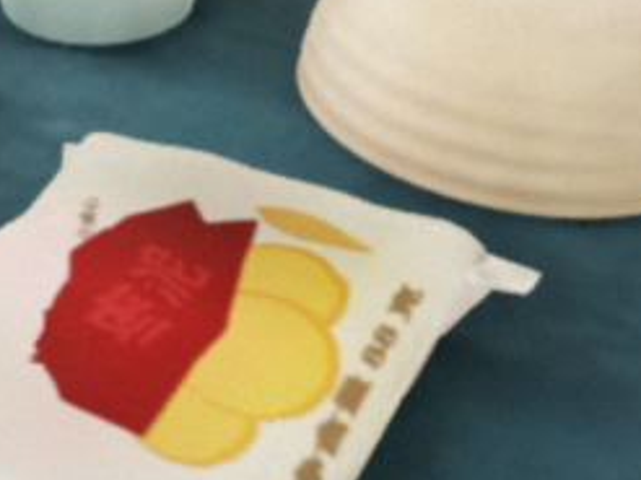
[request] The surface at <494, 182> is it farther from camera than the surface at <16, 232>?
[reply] yep
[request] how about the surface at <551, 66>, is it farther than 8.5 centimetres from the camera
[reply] yep
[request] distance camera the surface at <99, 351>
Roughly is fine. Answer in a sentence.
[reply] By my estimate, the surface at <99, 351> is 12 centimetres from the camera.
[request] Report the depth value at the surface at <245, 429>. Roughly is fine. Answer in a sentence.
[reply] The z-distance from the camera to the surface at <245, 429> is 12 centimetres.
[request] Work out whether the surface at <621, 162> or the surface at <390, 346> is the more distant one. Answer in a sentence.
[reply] Given the surface at <621, 162> and the surface at <390, 346>, the farther one from the lens is the surface at <621, 162>.
